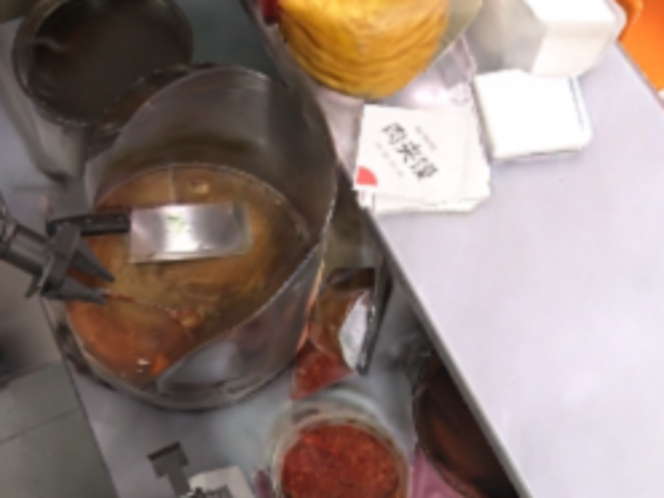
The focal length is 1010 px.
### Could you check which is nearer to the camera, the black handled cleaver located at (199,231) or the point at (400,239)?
The point at (400,239)

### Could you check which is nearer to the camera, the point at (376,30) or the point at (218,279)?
The point at (376,30)

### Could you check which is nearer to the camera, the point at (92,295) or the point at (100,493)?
The point at (92,295)

